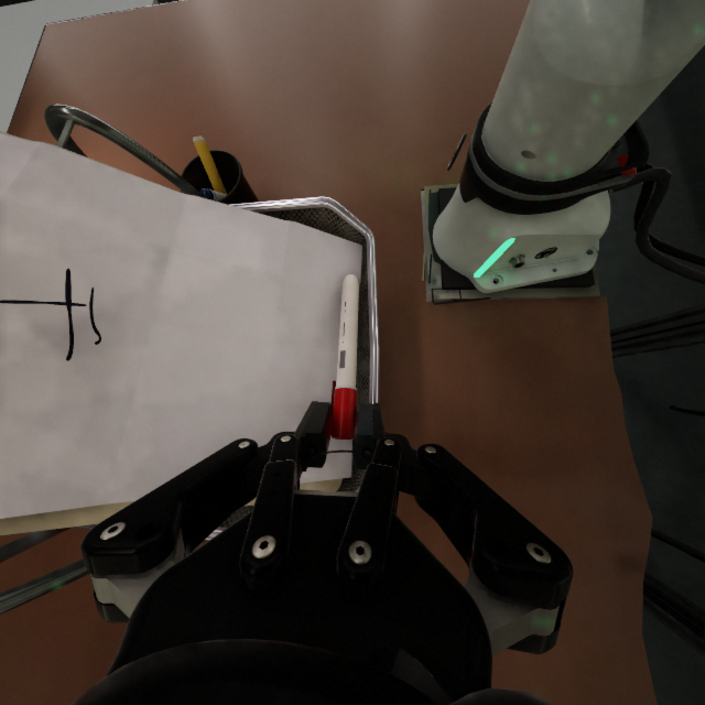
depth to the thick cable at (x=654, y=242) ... 30.6 cm
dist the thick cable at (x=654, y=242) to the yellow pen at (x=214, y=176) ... 60.2 cm
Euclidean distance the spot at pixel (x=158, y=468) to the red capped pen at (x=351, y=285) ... 18.2 cm
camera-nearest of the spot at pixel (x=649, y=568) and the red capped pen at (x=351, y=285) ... The red capped pen at (x=351, y=285)
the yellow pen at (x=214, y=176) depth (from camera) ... 33.6 cm
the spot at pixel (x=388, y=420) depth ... 33.6 cm
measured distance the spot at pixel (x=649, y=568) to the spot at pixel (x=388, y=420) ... 136.0 cm
